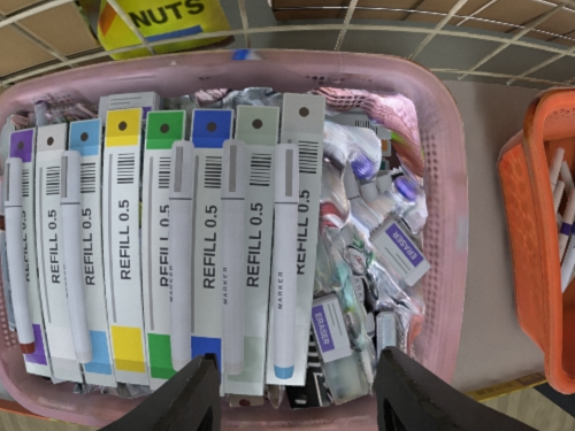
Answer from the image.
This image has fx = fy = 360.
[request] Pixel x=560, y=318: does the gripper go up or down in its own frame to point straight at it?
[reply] To aim directly at pixel x=560, y=318, the end effector must shift, in its own frame, down.
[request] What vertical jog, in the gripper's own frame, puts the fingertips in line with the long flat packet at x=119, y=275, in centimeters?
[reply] The gripper's vertical error to the long flat packet at x=119, y=275, expressed in its own frame, is 4.1 centimeters down.
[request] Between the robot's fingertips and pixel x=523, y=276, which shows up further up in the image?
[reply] In the image, pixel x=523, y=276 appears further up.
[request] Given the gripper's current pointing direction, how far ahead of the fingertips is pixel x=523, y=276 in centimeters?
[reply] It's 17.4 centimeters.
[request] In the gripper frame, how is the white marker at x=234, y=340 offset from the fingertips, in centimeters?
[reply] It's 3.4 centimeters left, 7.1 centimeters down and 9.3 centimeters forward in the gripper's frame.
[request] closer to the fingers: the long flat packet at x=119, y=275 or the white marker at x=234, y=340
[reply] The nearer one: the white marker.
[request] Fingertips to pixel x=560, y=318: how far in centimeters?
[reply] Approximately 24.2 centimeters.
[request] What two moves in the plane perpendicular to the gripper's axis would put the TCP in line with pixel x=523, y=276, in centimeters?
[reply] The in-plane displacement from the gripper axis to pixel x=523, y=276 amounts to 21.6 centimeters right and 8.1 centimeters down.
